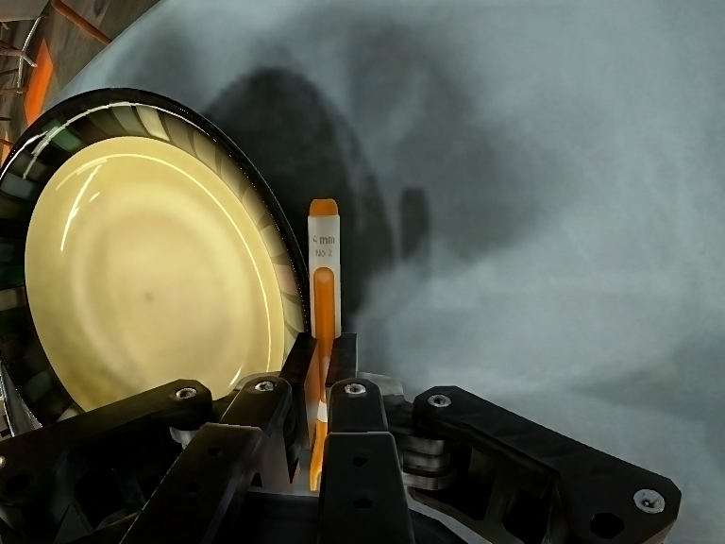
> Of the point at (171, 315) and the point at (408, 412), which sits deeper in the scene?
The point at (171, 315).
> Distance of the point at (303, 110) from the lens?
14.3 cm.
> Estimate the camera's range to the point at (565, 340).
11.2 cm.
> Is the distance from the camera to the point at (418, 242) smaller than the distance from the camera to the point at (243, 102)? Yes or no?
Yes.
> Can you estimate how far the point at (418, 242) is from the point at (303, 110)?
7.2 cm.
